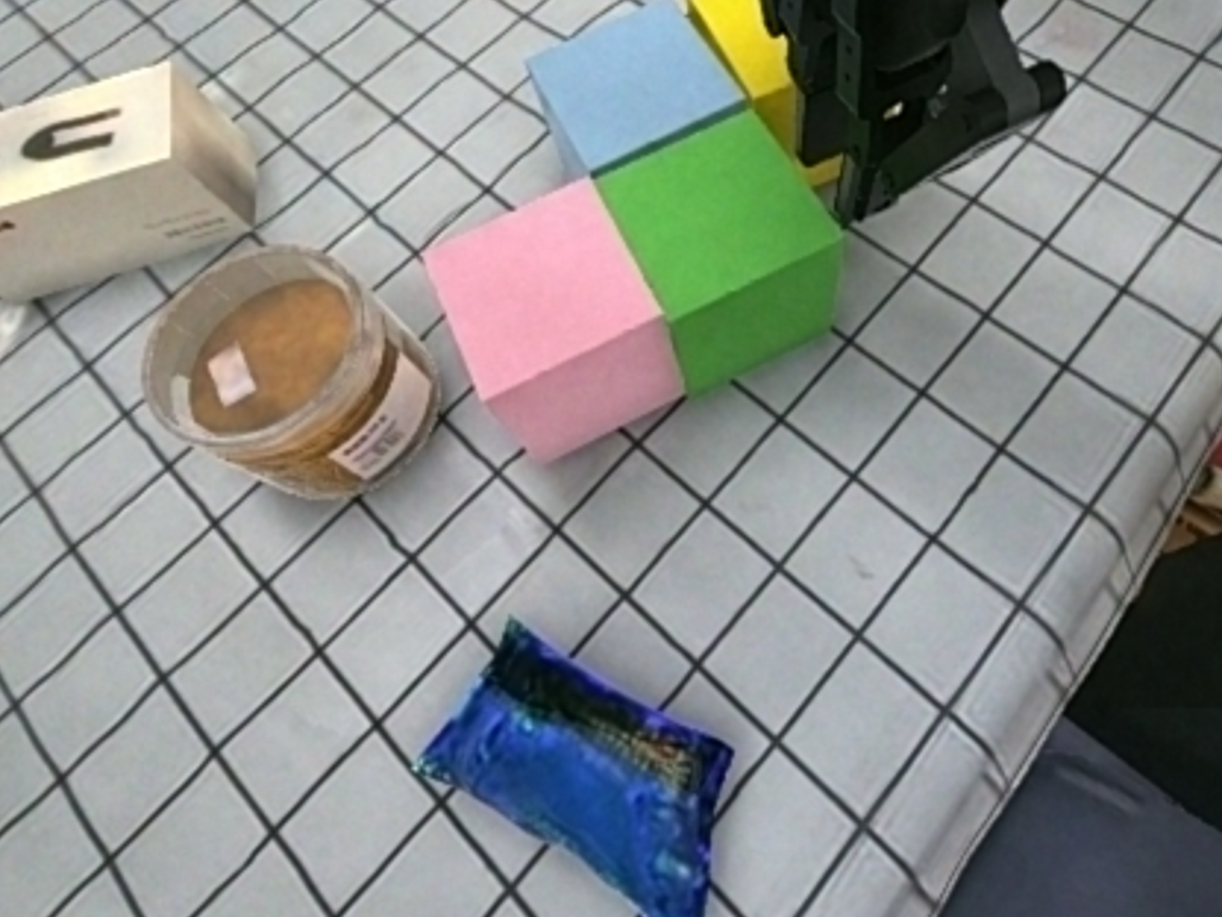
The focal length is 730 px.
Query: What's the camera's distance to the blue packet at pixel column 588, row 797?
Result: About 23.1 cm
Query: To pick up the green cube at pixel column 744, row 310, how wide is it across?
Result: About 7.0 cm
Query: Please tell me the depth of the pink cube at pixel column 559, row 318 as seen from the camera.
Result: About 25.5 cm
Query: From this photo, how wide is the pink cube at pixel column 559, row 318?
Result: About 6.8 cm
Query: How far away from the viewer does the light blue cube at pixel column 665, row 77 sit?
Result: About 29.7 cm
